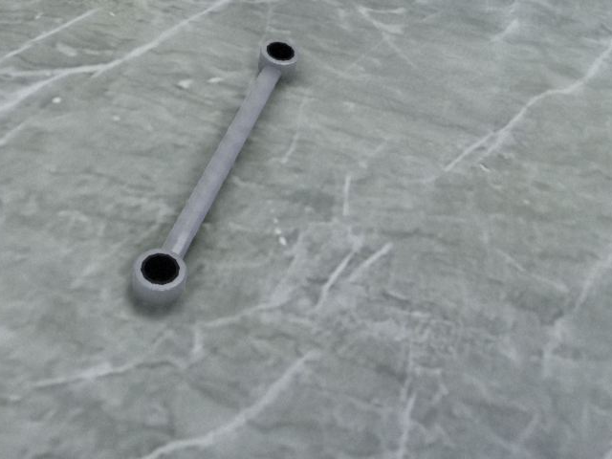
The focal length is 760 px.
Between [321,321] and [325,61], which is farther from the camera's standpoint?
[325,61]

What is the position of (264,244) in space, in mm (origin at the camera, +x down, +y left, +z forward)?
(5, 14, 261)

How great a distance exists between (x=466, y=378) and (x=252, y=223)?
89mm

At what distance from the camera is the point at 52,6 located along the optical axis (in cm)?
31.6

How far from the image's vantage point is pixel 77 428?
0.208 m

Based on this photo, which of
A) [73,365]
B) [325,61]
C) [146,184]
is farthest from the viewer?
[325,61]

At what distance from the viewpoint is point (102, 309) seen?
0.233 metres

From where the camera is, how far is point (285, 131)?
0.298 meters

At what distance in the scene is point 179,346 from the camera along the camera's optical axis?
23.0 cm

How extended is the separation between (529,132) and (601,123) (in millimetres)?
40

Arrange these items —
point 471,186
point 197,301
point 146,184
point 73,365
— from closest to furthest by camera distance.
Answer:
point 73,365 → point 197,301 → point 146,184 → point 471,186

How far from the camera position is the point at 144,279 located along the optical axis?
23.1 cm

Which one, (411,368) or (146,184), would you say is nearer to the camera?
(411,368)

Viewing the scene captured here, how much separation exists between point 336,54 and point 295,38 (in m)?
0.019

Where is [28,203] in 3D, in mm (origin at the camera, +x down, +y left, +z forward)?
(-9, 92, 252)

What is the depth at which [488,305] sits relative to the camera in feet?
0.866

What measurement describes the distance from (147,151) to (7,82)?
0.199 ft

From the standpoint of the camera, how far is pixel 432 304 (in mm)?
259

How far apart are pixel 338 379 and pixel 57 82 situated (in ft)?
0.513

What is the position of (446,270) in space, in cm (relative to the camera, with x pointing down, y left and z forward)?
(1.5, -5.0, 27.0)

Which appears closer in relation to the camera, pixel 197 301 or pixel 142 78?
pixel 197 301

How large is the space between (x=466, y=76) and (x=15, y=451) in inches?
9.58

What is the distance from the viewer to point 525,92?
345 millimetres
